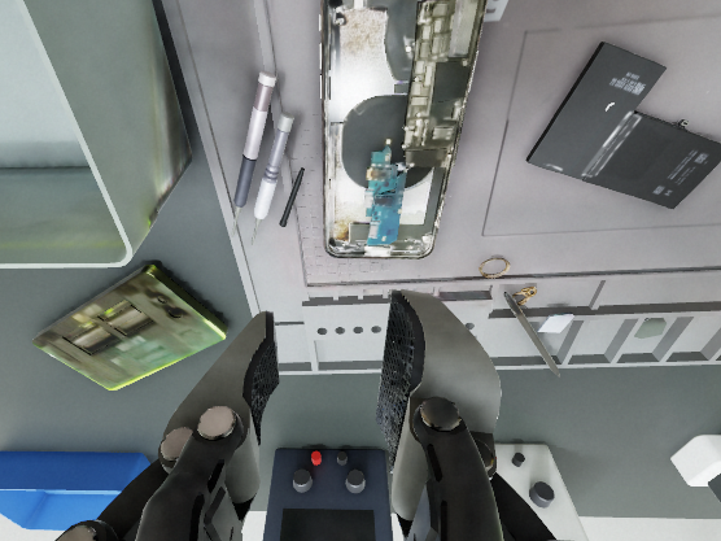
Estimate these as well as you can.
> Which side would I find the disassembled smartphone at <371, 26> on relative to my fingers, left or right?
Right.
> Sideways distance, fingertips to the flat rectangular case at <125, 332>?
16.1 cm to the left.
> Determine whether the gripper is lined up with the blue circuit board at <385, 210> to a tolerance of 1.9 cm.
Nope.
> In gripper-forward terms, how far away is the precision screwdriver at <263, 205> from the tips?
9.9 cm.
> What's the horizontal offset of the precision screwdriver at <263, 205> from the tool tip in this view?
4.1 cm to the left.
> Please find the distance between the spot at pixel <65, 187> and the gripper's fingertips.
16.2 cm.
